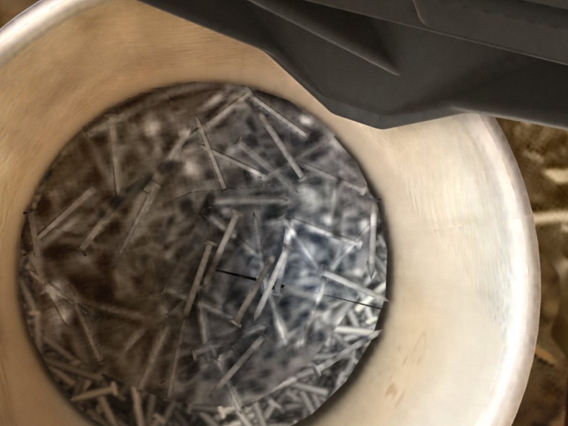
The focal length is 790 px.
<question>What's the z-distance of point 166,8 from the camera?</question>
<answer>10.0 centimetres.</answer>
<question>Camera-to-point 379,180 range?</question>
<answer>18.2 centimetres.</answer>
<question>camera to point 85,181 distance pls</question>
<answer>17.0 centimetres.</answer>
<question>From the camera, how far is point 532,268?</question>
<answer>12.1 centimetres.</answer>
